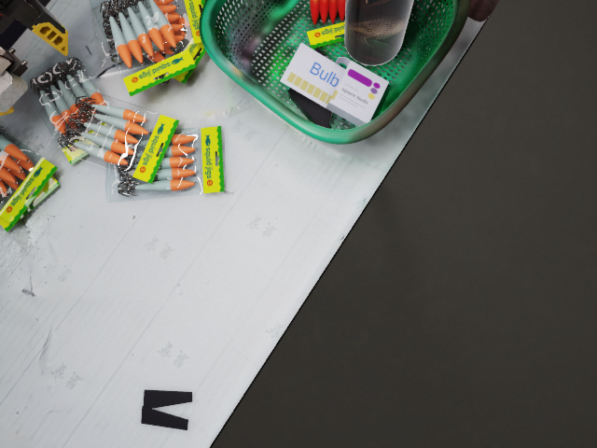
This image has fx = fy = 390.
**Question:** How far is the green plastic basket seen at (399, 87) to the bagged jig pack seen at (145, 63)?
**Answer:** 0.348 meters

**Question:** For the log: distance between the surface at (138, 319) and the surface at (53, 211)?
**Answer:** 0.199 meters

**Question:** Quick one: depth of the bagged jig pack seen at (145, 63)?
**Answer:** 0.522 meters

**Question:** How far apart, point to point, are the surface at (105, 294) and the surface at (206, 264)?
**Answer:** 0.141 meters

**Question:** From the camera, how far is the surface at (53, 211)?
**Answer:** 0.549 meters

**Question:** How far is the surface at (314, 80) from where the picture was taken?
**Answer:** 0.533 meters

